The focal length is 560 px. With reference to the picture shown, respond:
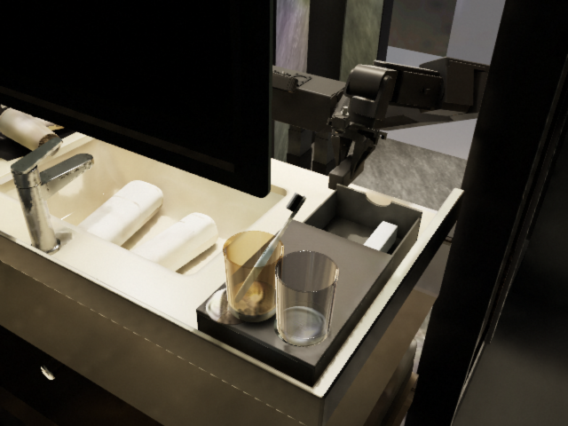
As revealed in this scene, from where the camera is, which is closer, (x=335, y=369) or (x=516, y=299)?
(x=335, y=369)

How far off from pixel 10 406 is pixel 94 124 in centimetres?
102.3

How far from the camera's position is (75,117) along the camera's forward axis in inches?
25.50

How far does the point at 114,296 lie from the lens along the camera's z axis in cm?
80.5

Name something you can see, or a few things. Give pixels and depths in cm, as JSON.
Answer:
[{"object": "chrome tap", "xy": [32, 187], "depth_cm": 89.5}, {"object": "drinking glass", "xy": [310, 314], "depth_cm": 65.6}, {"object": "rolled towel", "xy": [137, 203], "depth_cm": 124.6}, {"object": "coaster", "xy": [217, 303], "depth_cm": 75.2}]

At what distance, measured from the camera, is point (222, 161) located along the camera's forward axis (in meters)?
0.57

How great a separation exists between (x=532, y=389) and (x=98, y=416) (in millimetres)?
1339

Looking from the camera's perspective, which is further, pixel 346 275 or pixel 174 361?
pixel 174 361

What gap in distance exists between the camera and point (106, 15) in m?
0.56

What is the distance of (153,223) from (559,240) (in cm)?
144.5

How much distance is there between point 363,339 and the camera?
0.74 meters

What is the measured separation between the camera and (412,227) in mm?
942

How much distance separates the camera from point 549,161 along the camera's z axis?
154.7 cm

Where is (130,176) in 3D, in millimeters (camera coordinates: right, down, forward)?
(-374, -90, 1376)

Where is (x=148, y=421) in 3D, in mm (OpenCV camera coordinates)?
(-293, 451, 1219)

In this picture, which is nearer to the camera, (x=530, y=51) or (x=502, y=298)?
(x=530, y=51)

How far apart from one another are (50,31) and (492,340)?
1.80m

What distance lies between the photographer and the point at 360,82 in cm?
102.4
